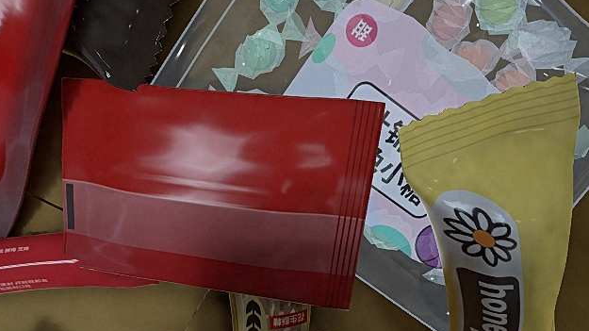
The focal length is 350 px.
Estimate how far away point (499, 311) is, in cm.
8.0
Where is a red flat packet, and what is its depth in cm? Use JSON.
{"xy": [142, 168], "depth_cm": 9.1}
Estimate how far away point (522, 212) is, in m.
0.069
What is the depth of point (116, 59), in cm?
8.9
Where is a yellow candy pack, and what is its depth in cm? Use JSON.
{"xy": [499, 319], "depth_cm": 8.1}
